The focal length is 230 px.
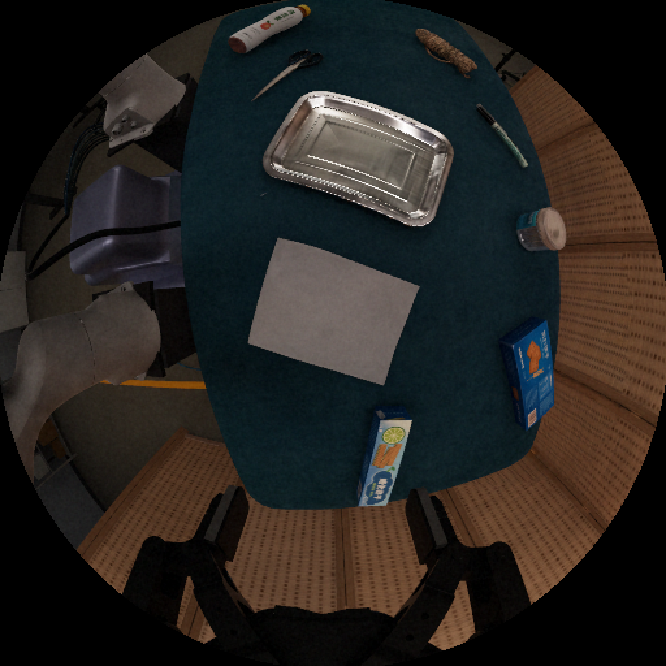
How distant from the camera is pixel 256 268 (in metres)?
0.307

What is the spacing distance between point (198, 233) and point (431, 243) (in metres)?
0.352

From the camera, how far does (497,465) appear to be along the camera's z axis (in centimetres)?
39.9

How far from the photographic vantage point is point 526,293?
12.46 inches

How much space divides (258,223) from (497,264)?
383 millimetres

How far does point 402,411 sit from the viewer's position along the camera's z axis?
13.10 inches

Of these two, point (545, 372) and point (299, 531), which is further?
point (299, 531)

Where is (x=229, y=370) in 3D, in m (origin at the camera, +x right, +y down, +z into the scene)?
(-0.163, 0.058, 0.337)

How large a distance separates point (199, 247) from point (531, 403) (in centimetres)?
64.5

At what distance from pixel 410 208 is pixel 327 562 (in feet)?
3.301

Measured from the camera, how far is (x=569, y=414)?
0.528 meters

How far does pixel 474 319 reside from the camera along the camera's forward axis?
1.068 feet

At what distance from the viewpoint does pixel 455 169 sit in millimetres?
274

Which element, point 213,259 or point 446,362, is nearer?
point 213,259

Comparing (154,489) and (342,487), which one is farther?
(154,489)

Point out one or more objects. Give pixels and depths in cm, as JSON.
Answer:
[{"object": "clear jar", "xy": [532, 242], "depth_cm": 26.6}, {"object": "metal tray", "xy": [384, 146], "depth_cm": 26.7}, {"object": "blue cookie box", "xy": [383, 426], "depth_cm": 30.9}, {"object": "paper sheet", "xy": [338, 310], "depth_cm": 31.8}]

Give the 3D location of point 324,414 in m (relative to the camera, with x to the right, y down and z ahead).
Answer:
(-0.013, 0.130, 0.354)

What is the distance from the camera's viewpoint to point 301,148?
0.267 meters
